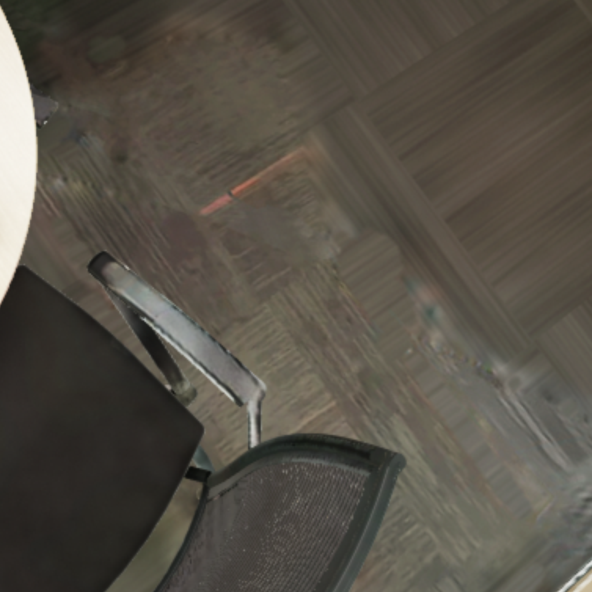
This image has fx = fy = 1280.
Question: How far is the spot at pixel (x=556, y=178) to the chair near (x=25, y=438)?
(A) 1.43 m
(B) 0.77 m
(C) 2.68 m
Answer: A

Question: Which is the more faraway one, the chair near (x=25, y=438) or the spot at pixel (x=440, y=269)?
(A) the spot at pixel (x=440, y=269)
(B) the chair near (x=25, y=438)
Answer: A

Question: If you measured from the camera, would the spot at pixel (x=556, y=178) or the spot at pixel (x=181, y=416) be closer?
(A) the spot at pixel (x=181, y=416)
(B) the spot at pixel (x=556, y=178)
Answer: A

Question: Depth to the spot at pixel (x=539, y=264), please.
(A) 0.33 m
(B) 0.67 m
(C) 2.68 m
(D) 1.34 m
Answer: C

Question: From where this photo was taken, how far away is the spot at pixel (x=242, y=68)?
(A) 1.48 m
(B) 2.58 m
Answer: B

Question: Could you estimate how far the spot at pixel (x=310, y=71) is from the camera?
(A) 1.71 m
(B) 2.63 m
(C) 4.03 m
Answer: B

